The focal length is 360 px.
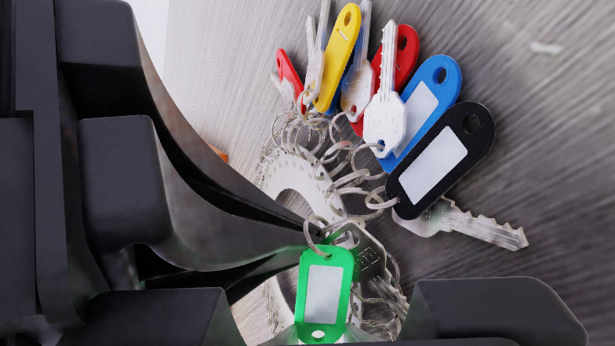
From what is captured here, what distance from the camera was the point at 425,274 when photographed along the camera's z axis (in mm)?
143

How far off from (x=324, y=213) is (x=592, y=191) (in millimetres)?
116

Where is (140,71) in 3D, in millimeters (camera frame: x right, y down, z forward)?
(-29, -17, 66)

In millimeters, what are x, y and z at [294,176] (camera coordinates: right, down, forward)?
(-7, 3, 213)

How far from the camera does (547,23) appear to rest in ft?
0.329

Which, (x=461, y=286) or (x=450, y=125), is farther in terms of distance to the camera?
(x=450, y=125)

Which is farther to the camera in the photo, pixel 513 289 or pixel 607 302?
pixel 607 302

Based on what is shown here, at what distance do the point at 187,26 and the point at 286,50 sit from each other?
30.1cm

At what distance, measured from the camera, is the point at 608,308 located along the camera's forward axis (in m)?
0.087

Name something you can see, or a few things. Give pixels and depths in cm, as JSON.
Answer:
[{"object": "green plastic key tag", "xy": [313, 312], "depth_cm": 14.9}, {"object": "black plastic key tag", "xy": [455, 154], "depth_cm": 12.1}, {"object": "red tag", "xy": [405, 70], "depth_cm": 14.2}]

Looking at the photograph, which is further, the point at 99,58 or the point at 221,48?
the point at 221,48

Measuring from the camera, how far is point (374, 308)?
0.174 m

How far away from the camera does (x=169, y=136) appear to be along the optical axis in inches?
3.21

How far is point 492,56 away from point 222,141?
0.310 m

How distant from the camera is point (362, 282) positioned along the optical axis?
0.146 metres

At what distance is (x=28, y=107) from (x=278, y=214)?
0.275ft

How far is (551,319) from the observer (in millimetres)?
44

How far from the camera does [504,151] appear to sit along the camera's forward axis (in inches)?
4.40
